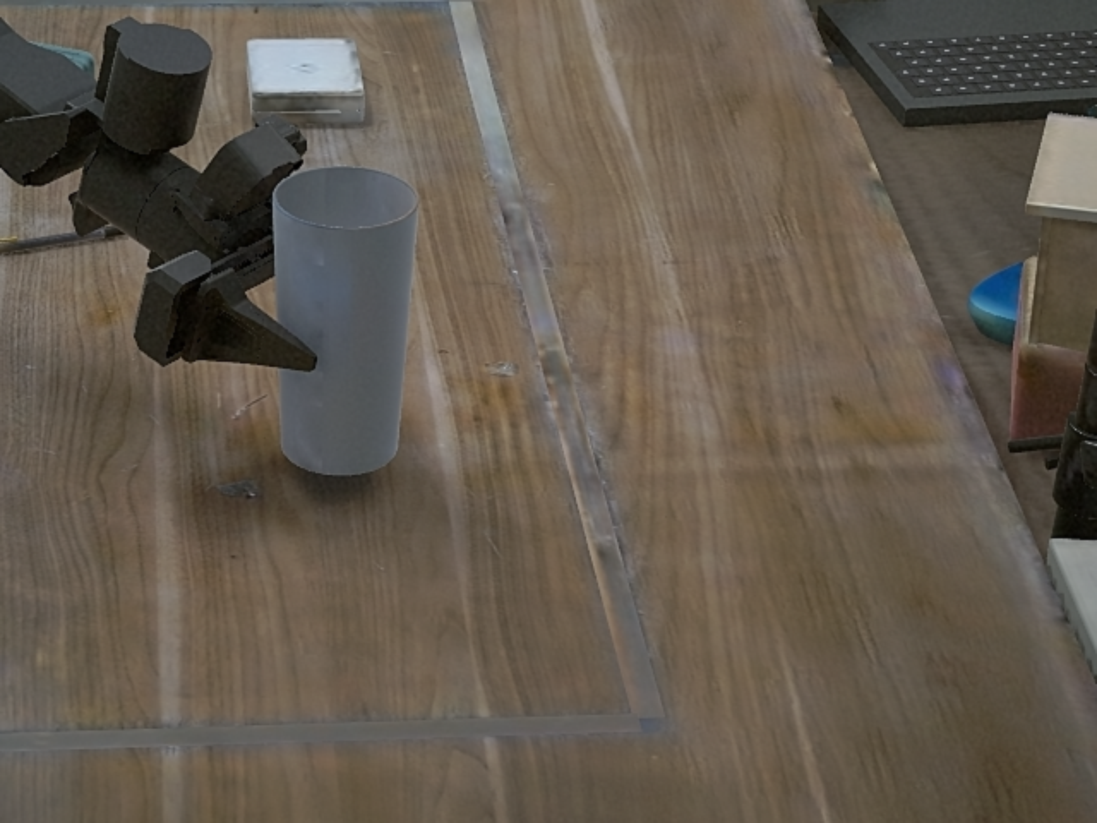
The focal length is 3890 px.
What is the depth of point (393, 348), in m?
2.303
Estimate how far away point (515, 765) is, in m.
2.093
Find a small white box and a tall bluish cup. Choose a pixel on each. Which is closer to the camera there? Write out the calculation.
Small white box: at (312, 69), depth ≈ 284.8 cm
Tall bluish cup: at (333, 407), depth ≈ 230.6 cm
Comparison: 230.6 < 284.8
Closer: tall bluish cup
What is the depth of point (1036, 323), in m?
2.567
